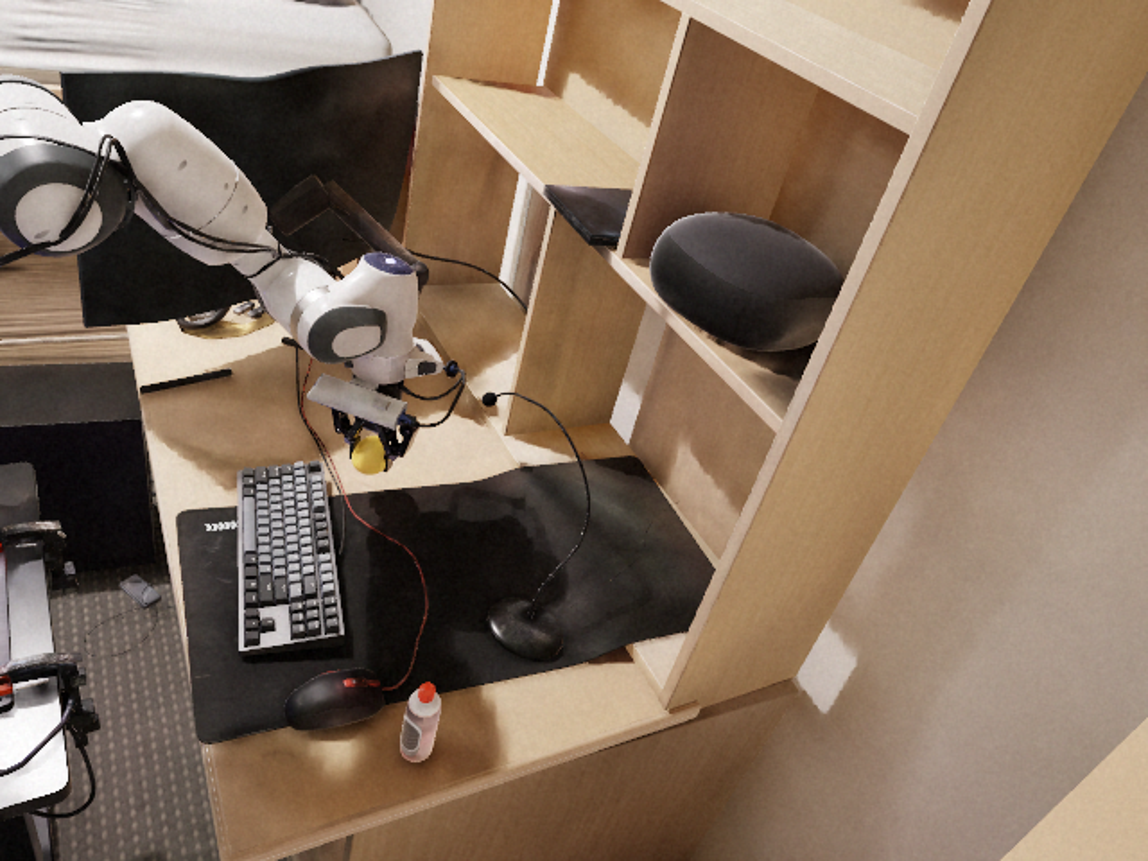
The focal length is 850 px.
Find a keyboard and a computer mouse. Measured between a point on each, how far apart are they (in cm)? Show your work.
Keyboard: at (296, 546), depth ≈ 122.6 cm
Computer mouse: at (307, 713), depth ≈ 102.8 cm
Gap in the image plane ≈ 19.2 cm
Depth gap = 122.6 − 102.8 = 19.8 cm
Straight-line distance = √(gap in the image plane² + depth gap²) = √(19.2² + 19.8²) = 27.6 cm
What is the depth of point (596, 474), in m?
1.528
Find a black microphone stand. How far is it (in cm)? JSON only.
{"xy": [533, 628], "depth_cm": 122.1}
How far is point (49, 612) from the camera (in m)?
1.106
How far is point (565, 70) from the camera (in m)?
1.709
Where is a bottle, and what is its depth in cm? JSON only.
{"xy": [424, 727], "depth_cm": 99.2}
